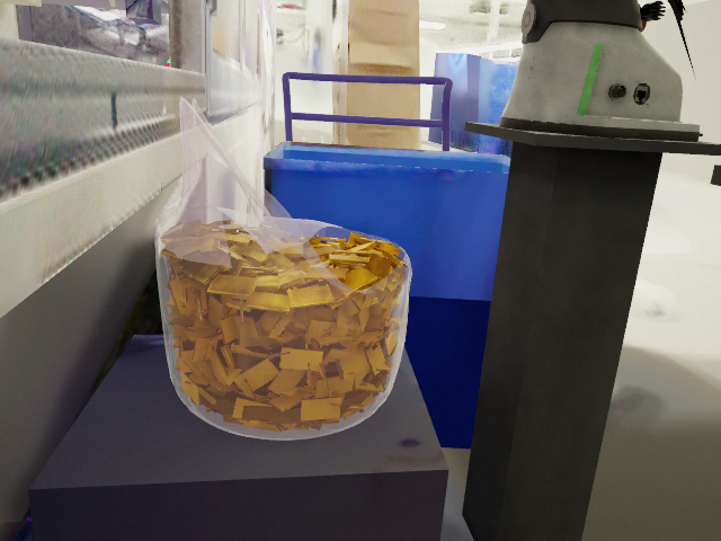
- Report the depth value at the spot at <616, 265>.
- About 0.72 m
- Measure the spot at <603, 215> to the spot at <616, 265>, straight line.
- About 0.07 m
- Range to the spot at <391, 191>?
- About 0.98 m
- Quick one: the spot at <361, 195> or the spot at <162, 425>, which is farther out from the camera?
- The spot at <361, 195>
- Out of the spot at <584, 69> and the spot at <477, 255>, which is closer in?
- The spot at <584, 69>
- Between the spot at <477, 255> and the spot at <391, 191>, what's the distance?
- About 0.19 m
